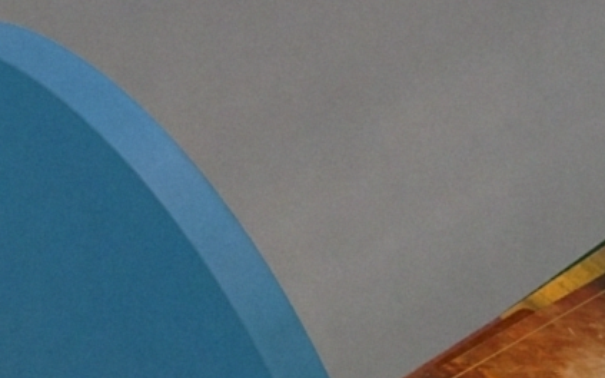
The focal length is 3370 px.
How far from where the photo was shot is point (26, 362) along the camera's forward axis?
32.24 inches

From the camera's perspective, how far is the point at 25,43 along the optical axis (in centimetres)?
75.5

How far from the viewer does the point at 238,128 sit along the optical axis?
129.4cm

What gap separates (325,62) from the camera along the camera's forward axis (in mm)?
1308

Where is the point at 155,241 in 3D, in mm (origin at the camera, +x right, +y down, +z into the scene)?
(-32, 11, 729)

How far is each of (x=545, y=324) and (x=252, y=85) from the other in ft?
1.083

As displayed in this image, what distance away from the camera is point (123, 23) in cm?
122.9

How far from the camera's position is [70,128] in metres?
0.738

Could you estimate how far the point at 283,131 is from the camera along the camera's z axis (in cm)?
131.1

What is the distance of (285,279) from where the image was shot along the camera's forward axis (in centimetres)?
135.3

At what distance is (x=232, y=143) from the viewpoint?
1296 mm

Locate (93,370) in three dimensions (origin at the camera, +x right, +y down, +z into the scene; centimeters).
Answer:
(-4.9, 4.2, 78.8)

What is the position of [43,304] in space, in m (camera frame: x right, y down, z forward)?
(-0.061, 0.027, 0.794)
